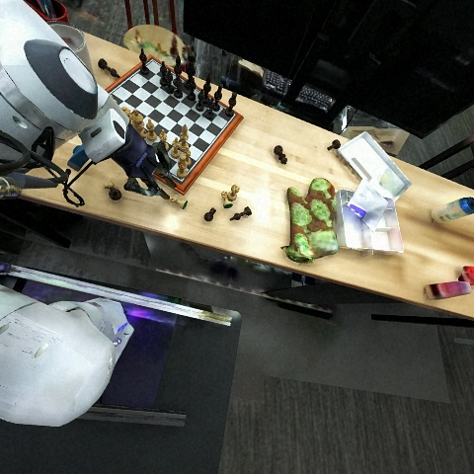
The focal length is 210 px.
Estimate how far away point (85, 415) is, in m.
0.501
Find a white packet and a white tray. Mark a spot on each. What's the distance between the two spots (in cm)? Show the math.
White packet: pixel (361, 200), depth ~ 72.5 cm
White tray: pixel (363, 157), depth ~ 85.9 cm
Offset across the image ~ 21.7 cm
Depth offset = 85.9 - 72.5 = 13.4 cm
Straight-line distance = sqrt(offset across the image**2 + depth offset**2) = sqrt(21.7**2 + 13.4**2) = 25.5 cm
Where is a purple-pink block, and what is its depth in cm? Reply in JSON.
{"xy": [442, 292], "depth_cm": 68.5}
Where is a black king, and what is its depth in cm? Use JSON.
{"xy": [192, 61], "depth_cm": 63.5}
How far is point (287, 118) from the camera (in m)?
0.820
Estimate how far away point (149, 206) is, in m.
0.585
